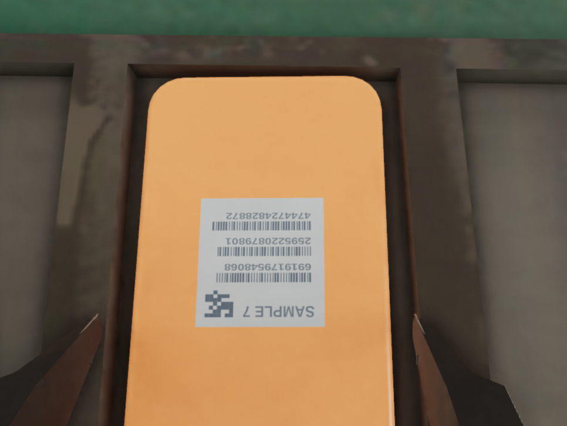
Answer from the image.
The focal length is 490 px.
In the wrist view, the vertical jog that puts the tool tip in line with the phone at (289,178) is 3.0 cm up.
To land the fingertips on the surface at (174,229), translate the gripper 2.6 cm left, 1.7 cm up and 1.6 cm forward.
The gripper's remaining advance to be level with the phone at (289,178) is 2.6 cm.
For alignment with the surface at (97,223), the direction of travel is left.
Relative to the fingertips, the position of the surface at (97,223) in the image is higher.
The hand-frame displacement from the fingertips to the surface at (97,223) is 5.0 cm left, 1.8 cm up and 1.8 cm forward.
